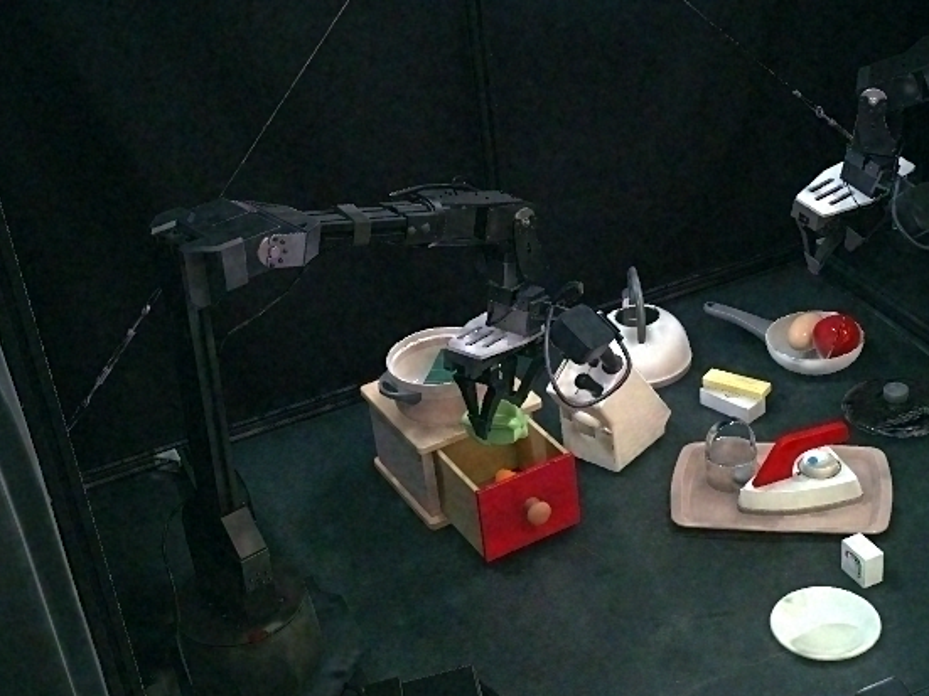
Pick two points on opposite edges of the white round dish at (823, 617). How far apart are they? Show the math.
Physical size ≈ 10.0 cm
Edge pixels: (770, 623), (881, 623)
Apparent size = 881 − 770 = 111 px
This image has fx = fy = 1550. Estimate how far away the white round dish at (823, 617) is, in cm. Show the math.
Distance from the camera = focal length × physical size ÷ apparent size = 1550 × 10.0 ÷ 111 = 139.6 cm
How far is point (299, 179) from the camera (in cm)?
175.1
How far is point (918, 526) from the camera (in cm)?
156.3
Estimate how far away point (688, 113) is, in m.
1.91
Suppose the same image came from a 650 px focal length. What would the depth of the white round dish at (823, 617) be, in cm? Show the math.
Distance from the camera = focal length × physical size ÷ apparent size = 650 × 10.0 ÷ 111 = 58.6 cm
